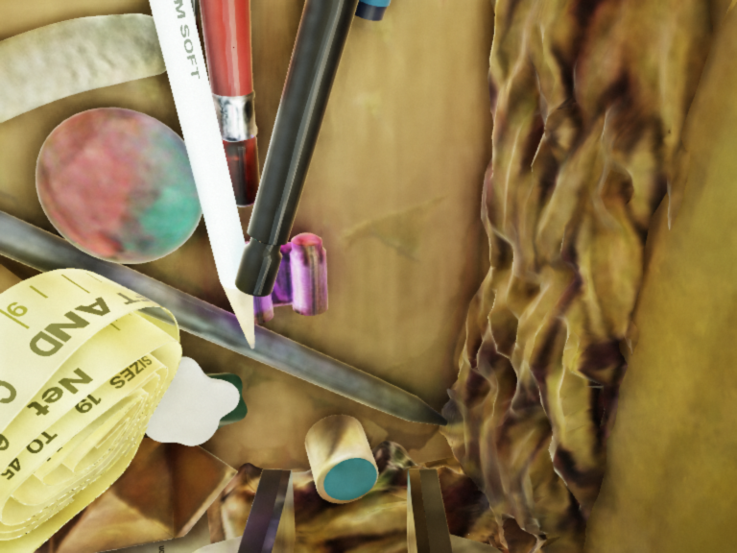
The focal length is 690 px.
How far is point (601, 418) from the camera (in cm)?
14.3
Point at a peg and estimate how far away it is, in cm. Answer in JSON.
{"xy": [339, 472], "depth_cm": 19.1}
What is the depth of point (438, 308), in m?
0.196
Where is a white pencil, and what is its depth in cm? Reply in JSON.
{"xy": [198, 136], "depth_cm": 13.8}
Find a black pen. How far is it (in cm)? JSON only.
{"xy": [254, 276], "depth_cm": 14.8}
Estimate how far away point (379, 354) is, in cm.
19.9
